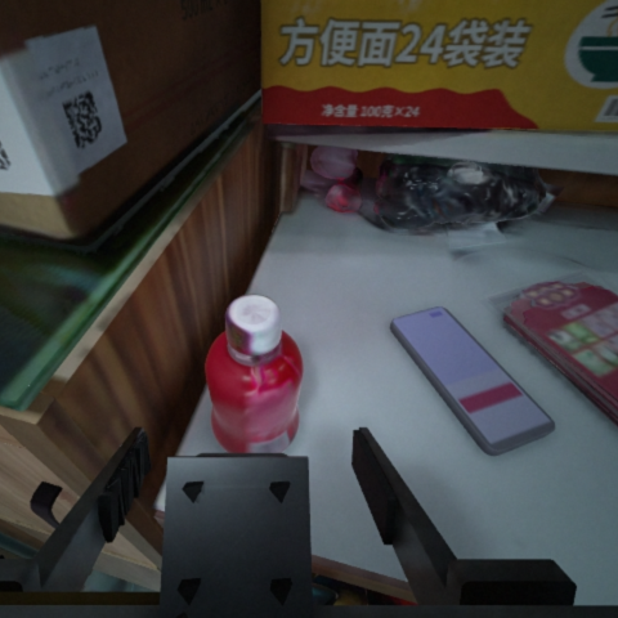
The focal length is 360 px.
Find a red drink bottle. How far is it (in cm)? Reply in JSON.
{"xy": [260, 381], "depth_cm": 23.3}
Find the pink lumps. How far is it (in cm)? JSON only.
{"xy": [348, 187], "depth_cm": 55.5}
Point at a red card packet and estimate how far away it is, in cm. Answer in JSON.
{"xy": [605, 327], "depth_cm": 37.9}
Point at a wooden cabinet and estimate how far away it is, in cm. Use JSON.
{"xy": [35, 487], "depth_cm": 30.0}
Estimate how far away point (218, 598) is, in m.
0.064
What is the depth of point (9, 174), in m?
0.224
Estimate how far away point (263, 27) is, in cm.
35.4
